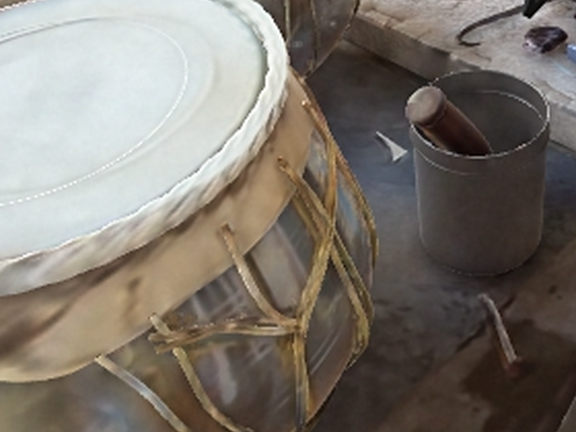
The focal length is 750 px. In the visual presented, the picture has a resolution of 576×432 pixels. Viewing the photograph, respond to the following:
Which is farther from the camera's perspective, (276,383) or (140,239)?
(276,383)

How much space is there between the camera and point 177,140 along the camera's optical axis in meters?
0.406

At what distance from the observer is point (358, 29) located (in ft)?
3.236

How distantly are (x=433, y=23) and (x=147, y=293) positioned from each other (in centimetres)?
65.2

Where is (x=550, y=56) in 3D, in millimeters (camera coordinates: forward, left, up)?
(830, -304, 185)

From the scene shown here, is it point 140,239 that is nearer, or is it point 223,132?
point 140,239

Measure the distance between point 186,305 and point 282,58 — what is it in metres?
0.148

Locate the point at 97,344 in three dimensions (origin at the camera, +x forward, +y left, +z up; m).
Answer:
(0.385, 0.088, -0.060)

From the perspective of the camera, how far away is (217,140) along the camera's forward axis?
40.0cm

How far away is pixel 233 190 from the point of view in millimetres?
397

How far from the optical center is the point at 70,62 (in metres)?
0.480

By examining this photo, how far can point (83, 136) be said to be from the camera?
1.391ft

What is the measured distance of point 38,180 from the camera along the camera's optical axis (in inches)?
15.93

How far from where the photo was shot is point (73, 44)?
0.496 metres

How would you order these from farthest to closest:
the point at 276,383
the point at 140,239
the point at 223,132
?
the point at 276,383
the point at 223,132
the point at 140,239

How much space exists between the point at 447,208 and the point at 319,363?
0.234 meters

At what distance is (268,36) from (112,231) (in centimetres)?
16.3

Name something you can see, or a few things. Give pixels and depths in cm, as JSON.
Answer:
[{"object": "dark grey metal cup", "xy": [461, 202], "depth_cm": 63.0}]
